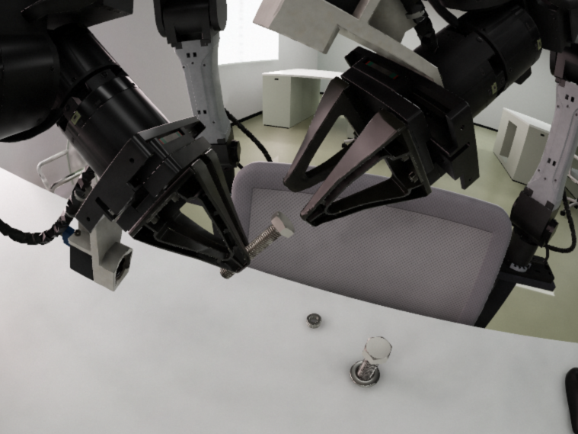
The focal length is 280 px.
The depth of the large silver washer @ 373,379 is twenty-eight centimetres.
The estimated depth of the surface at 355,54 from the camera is sixteen centimetres.
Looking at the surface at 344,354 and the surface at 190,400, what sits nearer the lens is the surface at 190,400.
